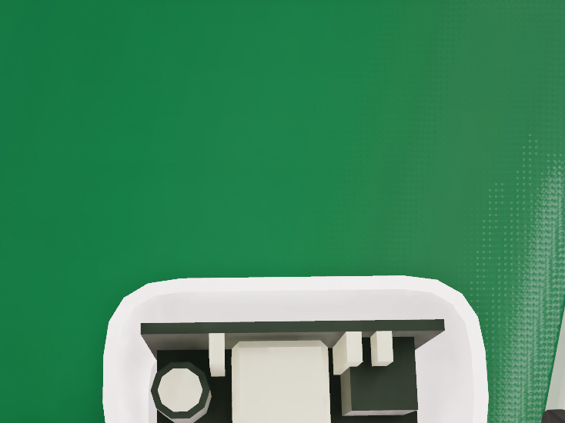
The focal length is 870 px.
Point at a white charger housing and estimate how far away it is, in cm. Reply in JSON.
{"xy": [198, 391], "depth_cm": 11.7}
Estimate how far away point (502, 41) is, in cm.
17.0
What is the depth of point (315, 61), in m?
0.170
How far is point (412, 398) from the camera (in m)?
0.118
